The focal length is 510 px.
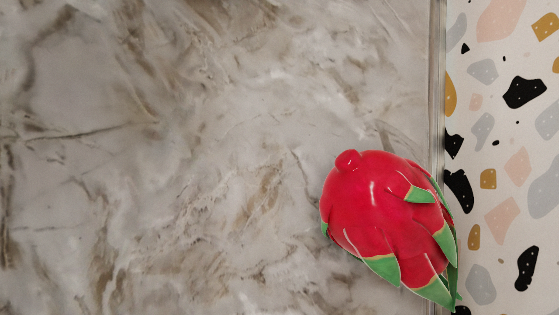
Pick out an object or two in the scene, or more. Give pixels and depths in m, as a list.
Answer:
- red dragon fruit (389, 230): 0.376 m

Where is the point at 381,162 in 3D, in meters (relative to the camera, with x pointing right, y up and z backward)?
(0.077, -0.004, -0.381)

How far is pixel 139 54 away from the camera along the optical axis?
1.241 ft

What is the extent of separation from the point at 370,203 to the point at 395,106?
0.168 meters

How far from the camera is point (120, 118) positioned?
364mm

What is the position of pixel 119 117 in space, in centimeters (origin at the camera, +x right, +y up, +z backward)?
(-11.5, 2.9, -36.4)

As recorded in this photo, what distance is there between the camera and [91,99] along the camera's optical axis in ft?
1.167

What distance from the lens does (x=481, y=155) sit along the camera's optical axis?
52.6cm

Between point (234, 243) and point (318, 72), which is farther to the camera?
point (318, 72)

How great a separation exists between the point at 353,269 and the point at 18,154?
0.287 metres

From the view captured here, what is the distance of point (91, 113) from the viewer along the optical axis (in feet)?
1.162

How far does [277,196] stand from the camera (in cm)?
42.3

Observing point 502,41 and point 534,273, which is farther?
point 502,41

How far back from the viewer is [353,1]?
498mm

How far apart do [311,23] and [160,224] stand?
22.9 centimetres

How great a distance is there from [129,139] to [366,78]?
241 mm

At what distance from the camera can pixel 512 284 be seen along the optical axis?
476mm
